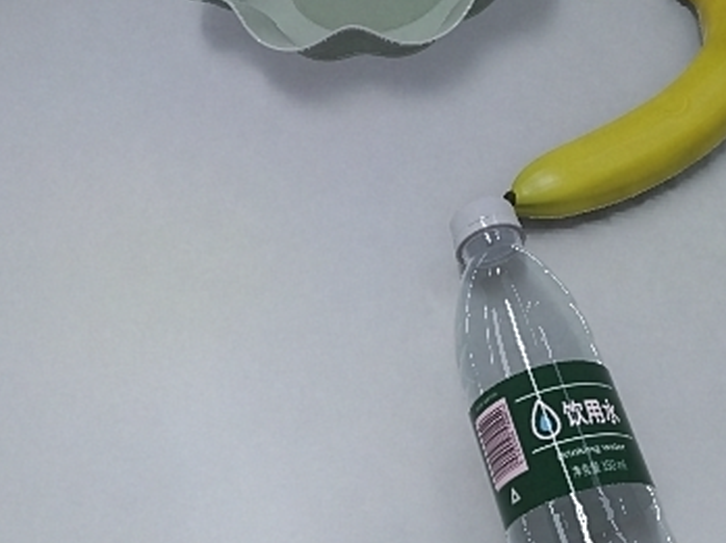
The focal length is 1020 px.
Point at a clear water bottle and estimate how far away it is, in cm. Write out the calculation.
Pixel: (614, 519)
Edges: (474, 433), (613, 383)
Size in the image = √((613 − 474)² + (433 − 383)²) = 148 px
Real size ≈ 5.8 cm
Distance from the camera = focal length × real size ÷ size in the image = 1020 × 5.8 ÷ 148 = 40.0 cm
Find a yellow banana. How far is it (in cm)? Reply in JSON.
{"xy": [577, 177], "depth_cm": 46.9}
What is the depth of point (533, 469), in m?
0.38
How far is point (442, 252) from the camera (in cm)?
50.0
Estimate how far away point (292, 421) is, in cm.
47.0
